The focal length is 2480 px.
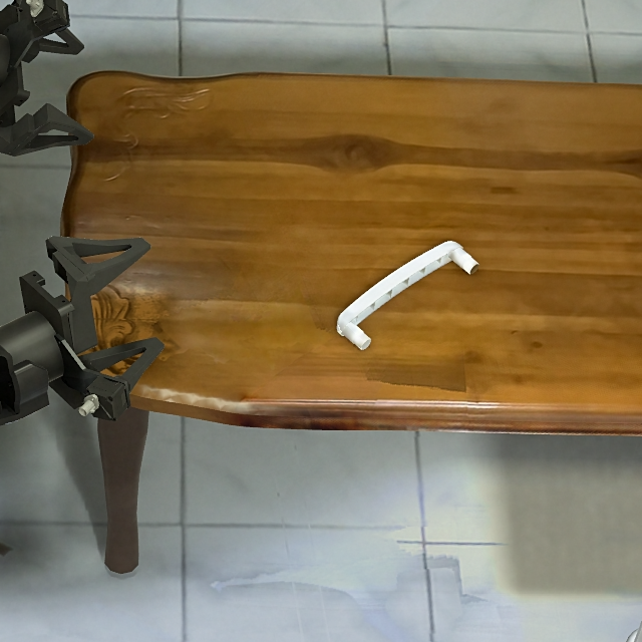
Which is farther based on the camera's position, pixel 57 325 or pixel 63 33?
pixel 63 33

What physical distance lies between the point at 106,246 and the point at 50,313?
76 mm

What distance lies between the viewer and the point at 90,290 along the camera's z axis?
1.942 m

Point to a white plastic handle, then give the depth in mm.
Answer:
(393, 283), 2787 mm

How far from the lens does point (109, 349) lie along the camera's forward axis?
6.757 ft

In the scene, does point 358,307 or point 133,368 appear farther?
point 358,307

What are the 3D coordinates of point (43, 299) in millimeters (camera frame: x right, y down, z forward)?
(-218, -17, 1955)

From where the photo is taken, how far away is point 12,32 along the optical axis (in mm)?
2279

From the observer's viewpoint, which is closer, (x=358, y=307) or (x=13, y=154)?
(x=13, y=154)

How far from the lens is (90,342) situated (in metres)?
1.969

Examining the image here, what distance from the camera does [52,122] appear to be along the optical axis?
2.264m

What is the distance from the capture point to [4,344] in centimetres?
194.8

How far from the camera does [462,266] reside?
2.821 meters

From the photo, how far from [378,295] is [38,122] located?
2.024 ft

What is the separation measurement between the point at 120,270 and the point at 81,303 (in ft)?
0.146

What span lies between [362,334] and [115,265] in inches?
31.90

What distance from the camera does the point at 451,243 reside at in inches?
111.41

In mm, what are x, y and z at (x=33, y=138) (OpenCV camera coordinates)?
(-267, -169, 2310)
